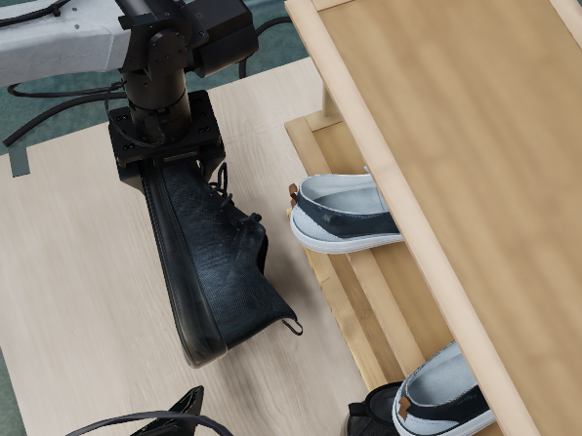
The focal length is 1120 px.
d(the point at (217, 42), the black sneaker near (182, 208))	0.178 m.
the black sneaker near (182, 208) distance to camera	1.108 m.
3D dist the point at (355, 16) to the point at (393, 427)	0.384 m.
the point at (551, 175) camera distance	0.875 m.
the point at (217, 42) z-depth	1.022 m.
